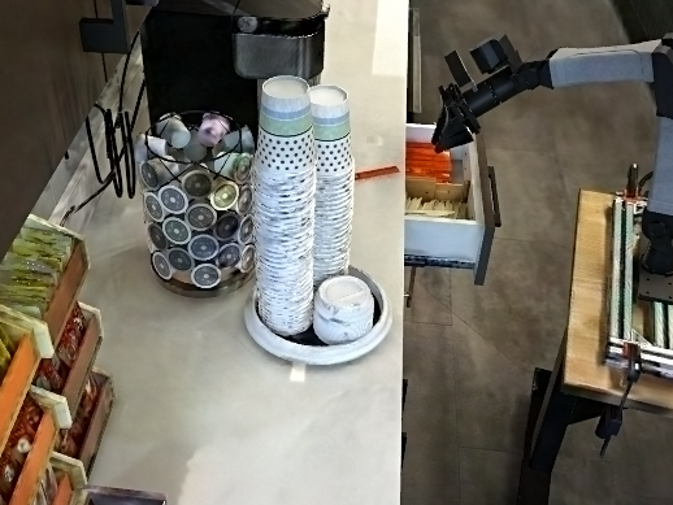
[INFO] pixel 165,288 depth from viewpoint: 4.7 feet
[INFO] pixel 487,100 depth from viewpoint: 5.3 feet
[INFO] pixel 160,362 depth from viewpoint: 4.2 feet
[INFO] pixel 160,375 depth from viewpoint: 4.2 feet
